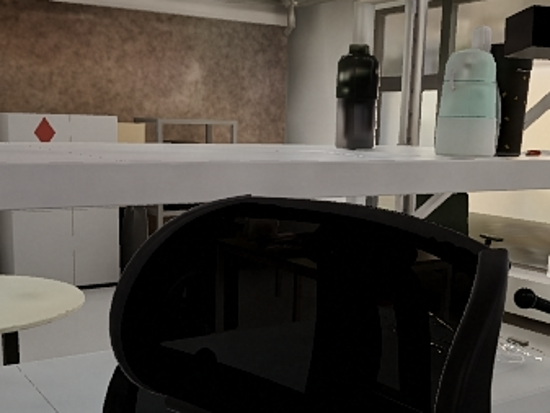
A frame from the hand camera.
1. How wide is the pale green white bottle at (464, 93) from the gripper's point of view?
~0.10 metres.
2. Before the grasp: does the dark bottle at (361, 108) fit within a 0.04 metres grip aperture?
No.
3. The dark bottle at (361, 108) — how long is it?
~0.20 metres.
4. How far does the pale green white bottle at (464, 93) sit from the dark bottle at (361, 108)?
~0.28 metres.
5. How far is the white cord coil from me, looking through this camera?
~1.51 metres.
